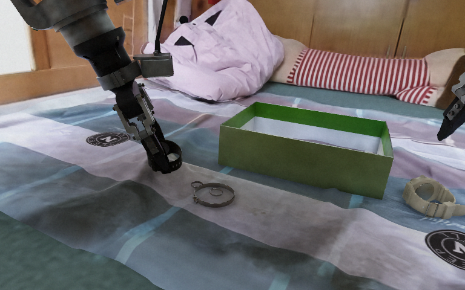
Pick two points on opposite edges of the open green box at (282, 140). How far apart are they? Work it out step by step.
True size ≈ 26.8 cm
Edges: (219, 128), (392, 162)
Size in pixels = sqrt((392 - 219)^2 + (162 - 128)^2) = 176 px
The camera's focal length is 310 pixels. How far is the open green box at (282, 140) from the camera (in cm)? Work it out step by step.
Distance from the camera = focal length * true size / size in pixels = 310 * 26.8 / 176 = 47.2 cm
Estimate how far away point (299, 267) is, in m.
0.324
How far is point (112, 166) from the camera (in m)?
0.510
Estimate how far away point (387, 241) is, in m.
0.374
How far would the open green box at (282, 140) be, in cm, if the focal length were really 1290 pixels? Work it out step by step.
Distance from the camera = focal length * true size / size in pixels = 1290 * 26.8 / 176 = 196.4 cm
